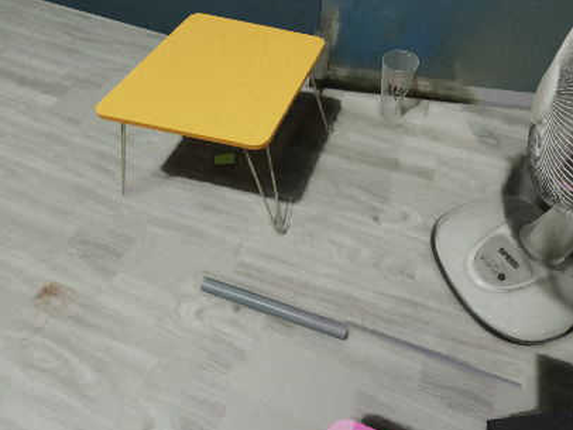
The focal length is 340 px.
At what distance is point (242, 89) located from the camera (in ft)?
2.41

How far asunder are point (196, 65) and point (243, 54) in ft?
0.36

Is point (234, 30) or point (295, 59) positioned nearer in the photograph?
point (295, 59)

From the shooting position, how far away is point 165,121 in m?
0.68

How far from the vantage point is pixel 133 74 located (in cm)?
76.1

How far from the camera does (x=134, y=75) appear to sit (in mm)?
758

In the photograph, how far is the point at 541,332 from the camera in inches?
26.81

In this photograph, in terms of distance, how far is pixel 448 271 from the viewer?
76.7 centimetres

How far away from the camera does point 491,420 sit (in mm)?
600

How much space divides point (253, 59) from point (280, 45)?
0.09 meters

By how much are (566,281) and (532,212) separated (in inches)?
7.52

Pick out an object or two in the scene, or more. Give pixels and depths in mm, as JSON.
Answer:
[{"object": "clear cup", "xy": [398, 82], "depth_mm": 970}, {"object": "low table", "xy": [209, 68], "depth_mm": 775}, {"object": "gray floor fan", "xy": [537, 296], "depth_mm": 704}, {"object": "gray pipe", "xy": [323, 327], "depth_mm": 687}]

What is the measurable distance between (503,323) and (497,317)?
0.048 ft

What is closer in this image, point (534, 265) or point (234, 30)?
point (534, 265)

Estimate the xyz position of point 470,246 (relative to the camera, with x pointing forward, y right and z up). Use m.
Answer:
(0.777, 0.429, -0.072)

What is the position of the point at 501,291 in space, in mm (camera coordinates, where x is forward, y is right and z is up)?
(714, 464, -164)

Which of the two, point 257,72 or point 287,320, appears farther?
point 257,72

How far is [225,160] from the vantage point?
3.161ft
